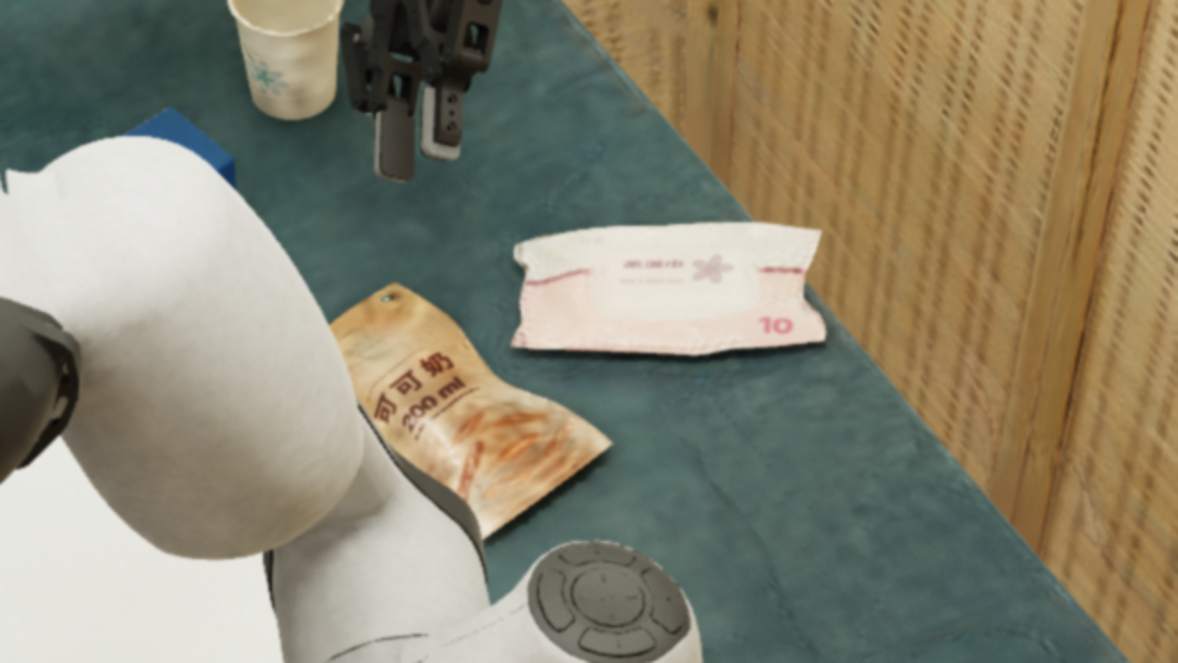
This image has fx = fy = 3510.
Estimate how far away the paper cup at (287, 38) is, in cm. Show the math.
True span ≈ 6.2 cm
Endpoints: (239, 38), (338, 38)
Span in the image = 338 - 239 = 99 px
Depth = focal length × true span / span in the image = 3510 × 6.2 / 99 = 219.8 cm
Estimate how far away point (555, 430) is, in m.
2.03
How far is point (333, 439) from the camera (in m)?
1.34
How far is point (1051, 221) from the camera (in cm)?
245.7
